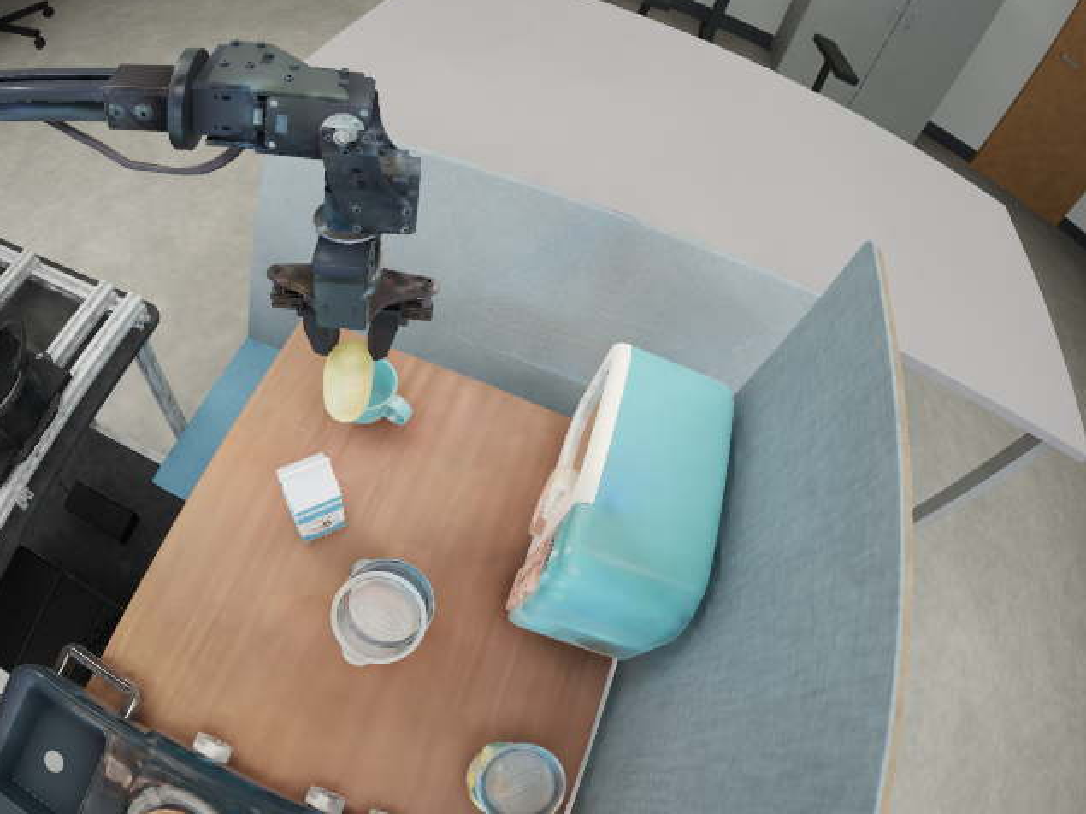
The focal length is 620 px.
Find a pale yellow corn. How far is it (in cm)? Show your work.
Pixel: (349, 389)
Endpoints: (323, 378), (372, 382)
Span in pixels = √((372 - 323)² + (382 - 378)²) = 49 px
Real span ≈ 3.2 cm
Distance from the camera = focal length · real span / span in pixels = 620 · 3.2 / 49 = 40.5 cm
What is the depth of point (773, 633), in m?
0.28
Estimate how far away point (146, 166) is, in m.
0.28
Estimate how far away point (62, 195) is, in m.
1.51
